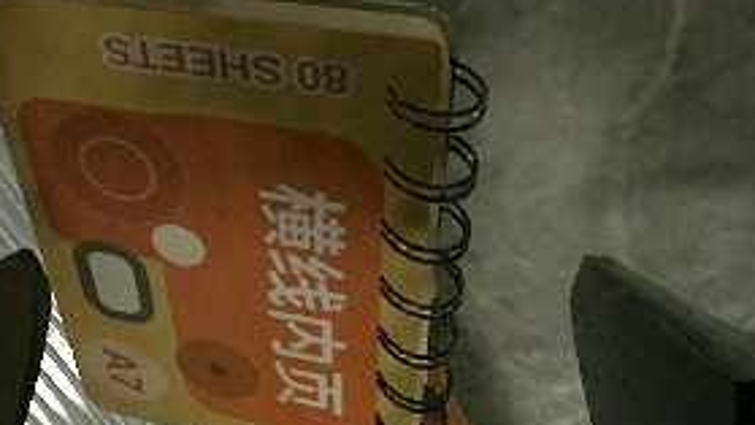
Give the lateral move that would center the gripper on the surface at <599, 87>.
(a) left 46 mm
(b) right 46 mm

b

How far in front of the end effector tip, along its axis, is the surface at <599, 87>?
(a) 41 mm
(b) 9 mm
(c) 19 mm

c

